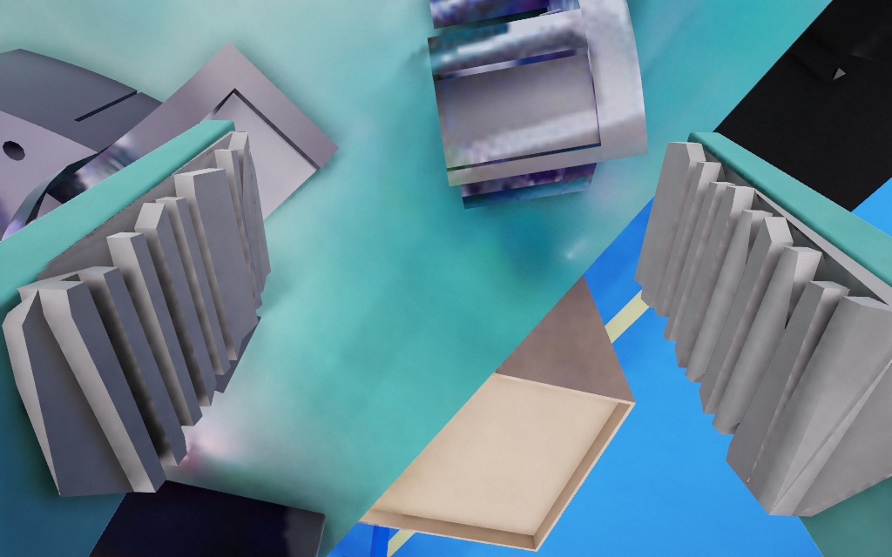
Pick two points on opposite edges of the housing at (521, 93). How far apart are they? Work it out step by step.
Actual size: about 4.1 cm
Edges: (437, 106), (640, 75)
Apparent size = sqrt((640 - 437)^2 + (106 - 75)^2) = 205 px
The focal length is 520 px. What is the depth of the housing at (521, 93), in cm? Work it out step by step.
Depth = focal length * actual size / apparent size = 520 * 4.1 / 205 = 10.4 cm
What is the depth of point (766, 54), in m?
0.150
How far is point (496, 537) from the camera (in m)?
0.886
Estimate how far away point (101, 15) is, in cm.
14.5
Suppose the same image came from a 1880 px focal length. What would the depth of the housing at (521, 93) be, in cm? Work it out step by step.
Depth = focal length * actual size / apparent size = 1880 * 4.1 / 205 = 37.6 cm
